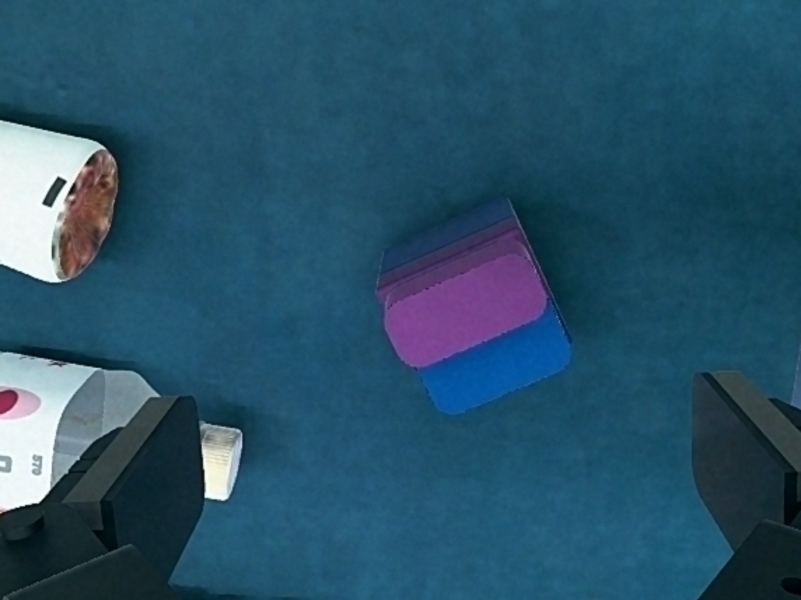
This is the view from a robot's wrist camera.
In this image, how far are the gripper's fingertips from the purple block at x=444, y=325, in millimetres? Say it as you would aloud. -> One hundred sixty-nine millimetres.
Give me the in-plane correction for aiming the gripper at the spot at pixel x=35, y=439. (in millimetres) Say it as you would aloud. -> Left by one hundred seventy-two millimetres, down by ninety-six millimetres.
gripper pushed 100 millimetres where it points... still short of the spot at pixel x=35, y=439? -> Yes.
